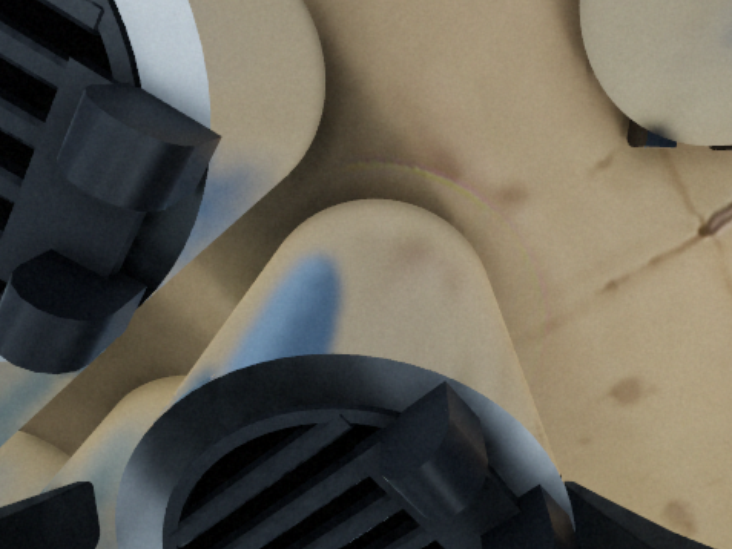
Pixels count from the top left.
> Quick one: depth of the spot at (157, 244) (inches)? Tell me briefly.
Close to 3.2 inches.
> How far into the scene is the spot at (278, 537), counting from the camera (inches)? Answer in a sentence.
That's 4.0 inches.
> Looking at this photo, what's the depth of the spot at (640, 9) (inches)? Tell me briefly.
Somewhere near 4.7 inches.
